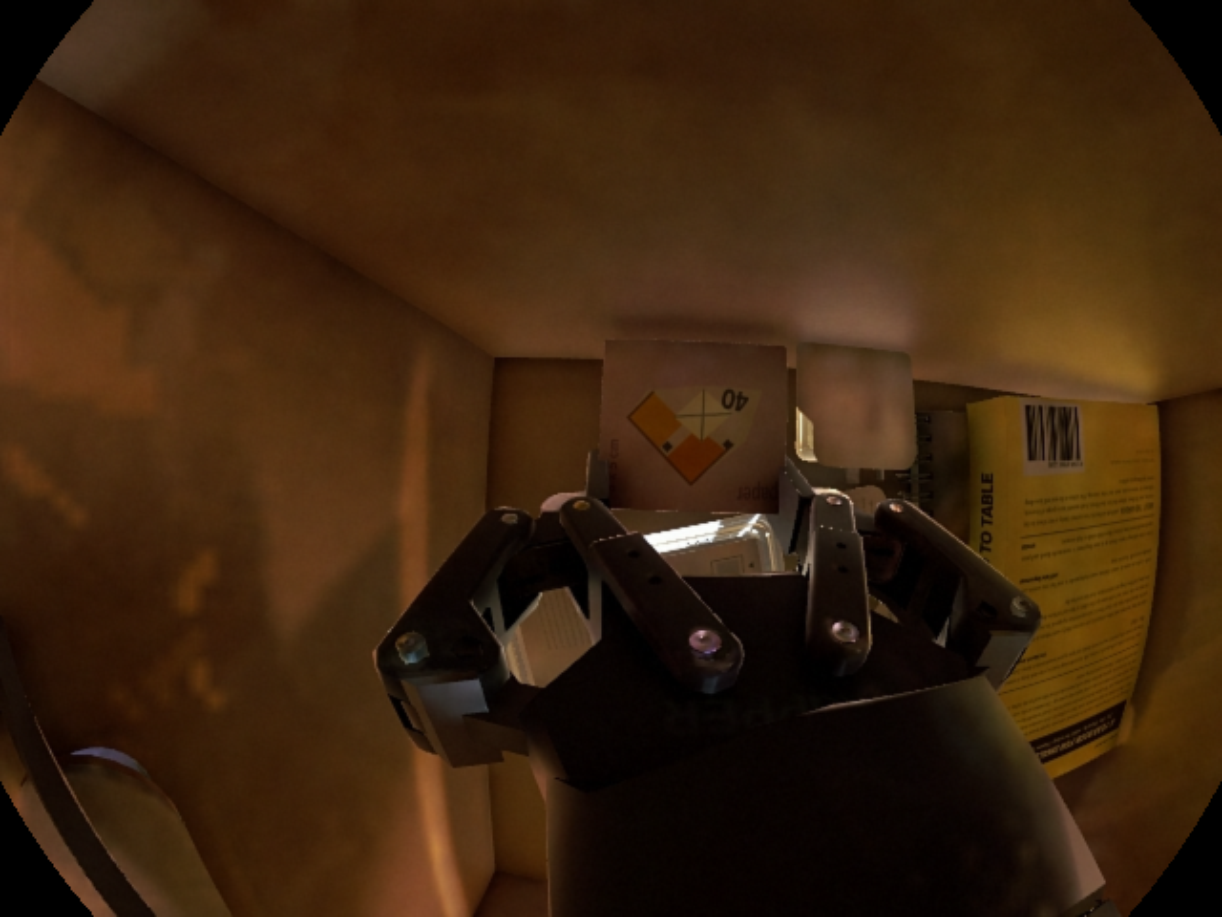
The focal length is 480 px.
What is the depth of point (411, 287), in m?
0.126
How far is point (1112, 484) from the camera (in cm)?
13.9
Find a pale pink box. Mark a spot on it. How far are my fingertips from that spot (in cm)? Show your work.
Where the fingertips would meet: pixel (685, 469), depth ≈ 17.1 cm
Pale pink box: pixel (659, 425), depth ≈ 15.2 cm
Forward = object depth − fingertip depth = 15.2 − 17.1 = -1.9 cm
Right of the fingertips ≈ -1.1 cm
Down from the fingertips ≈ -1.5 cm
Straight-line distance = √(forward² + right² + down²) = √((-1.9)² + (-1.1)² + (-1.5)²) = 2.7 cm
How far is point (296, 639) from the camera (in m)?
0.095
